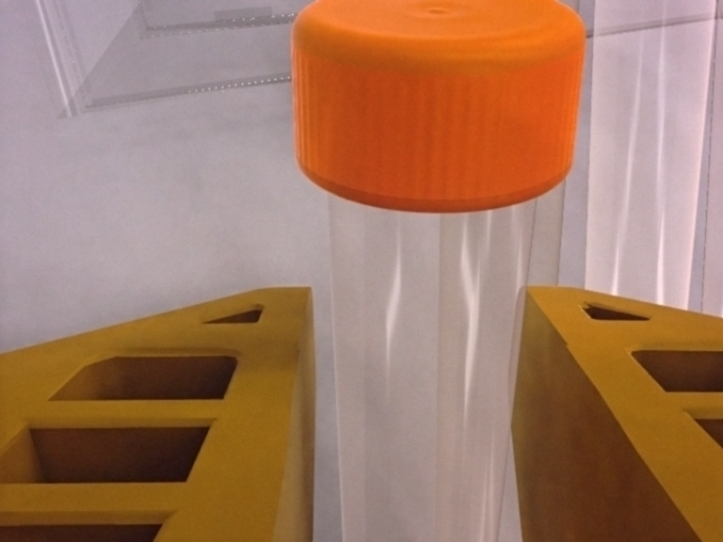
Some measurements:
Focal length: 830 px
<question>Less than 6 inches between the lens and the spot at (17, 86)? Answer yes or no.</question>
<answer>Yes.</answer>
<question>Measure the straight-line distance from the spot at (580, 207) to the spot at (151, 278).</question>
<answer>3 inches.</answer>
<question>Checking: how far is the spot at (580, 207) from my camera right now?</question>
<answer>6 inches.</answer>
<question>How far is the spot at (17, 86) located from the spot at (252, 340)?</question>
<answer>3 inches.</answer>
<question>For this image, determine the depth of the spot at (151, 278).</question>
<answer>5 inches.</answer>
